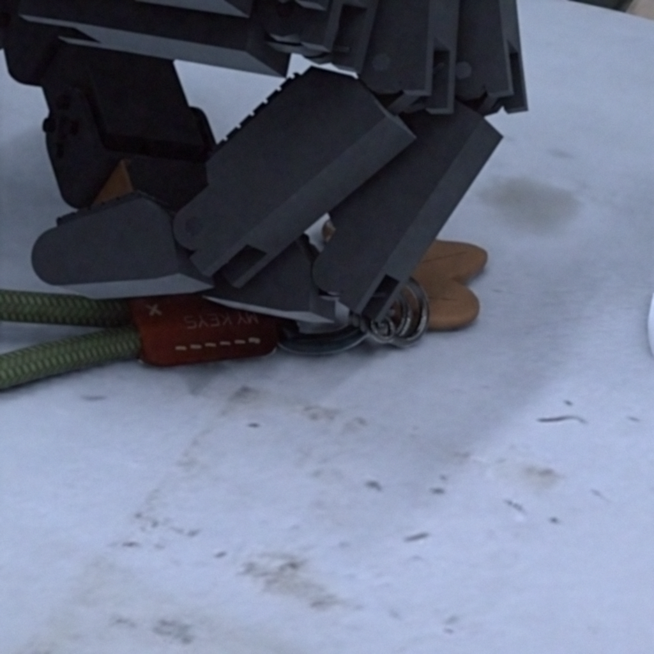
[INFO] measured depth of point (x=183, y=318): 0.555 meters
[INFO] point (x=85, y=200) camera range: 0.585 meters
[INFO] range to point (x=509, y=28): 0.538 meters
[INFO] point (x=487, y=45) depth (from camera): 0.527 meters
